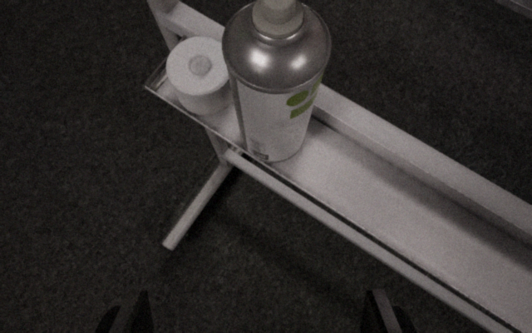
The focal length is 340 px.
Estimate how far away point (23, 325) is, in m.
0.897
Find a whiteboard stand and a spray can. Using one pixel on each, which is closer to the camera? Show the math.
Whiteboard stand: at (408, 176), depth ~ 32.7 cm
Spray can: at (263, 71), depth ~ 18.8 cm
Depths: 18.8 < 32.7
Closer to the camera: spray can
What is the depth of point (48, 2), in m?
1.184
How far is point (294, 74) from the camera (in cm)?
19.0
